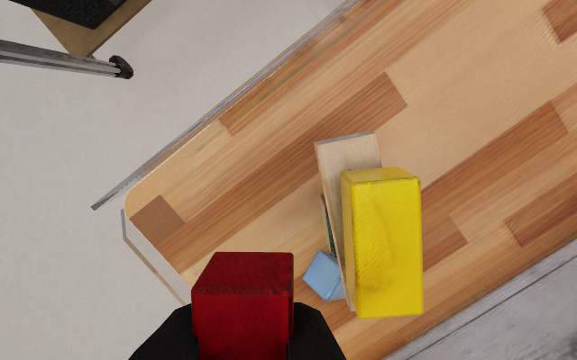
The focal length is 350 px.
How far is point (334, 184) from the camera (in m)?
0.168
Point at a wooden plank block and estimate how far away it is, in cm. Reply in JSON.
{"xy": [342, 154], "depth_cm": 16.5}
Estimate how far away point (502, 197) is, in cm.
27.0
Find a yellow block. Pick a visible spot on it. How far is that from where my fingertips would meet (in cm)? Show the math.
Where the fingertips would meet: at (251, 330), depth ≈ 12.3 cm
Yellow block: at (381, 205), depth ≈ 14.0 cm
Ahead = object depth − fingertip depth = 14.0 − 12.3 = 1.7 cm
Right of the fingertips ≈ 5.1 cm
Down from the fingertips ≈ -4.3 cm
Distance = √(ahead² + right² + down²) = √(1.7² + 5.1² + (-4.3)²) = 6.9 cm
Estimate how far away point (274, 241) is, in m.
0.279
